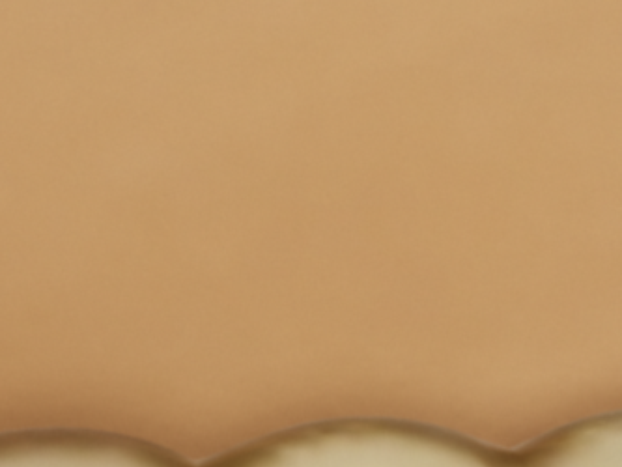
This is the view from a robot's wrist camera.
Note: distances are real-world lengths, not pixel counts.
Work out how far point 111,277 is from point 226,174. 0.009 m
Looking at this photo, what's the depth of point 19,424? 0.103 m
I'd like the distance from the camera to point 423,139. 0.097 m
How far are point 423,139 and point 609,154 from each other? 0.011 m
What distance separates point 609,154 from the camera? 0.099 m
How far do you reckon point 559,107 is from point 19,424? 0.037 m
Range to point 111,277? 0.099 m
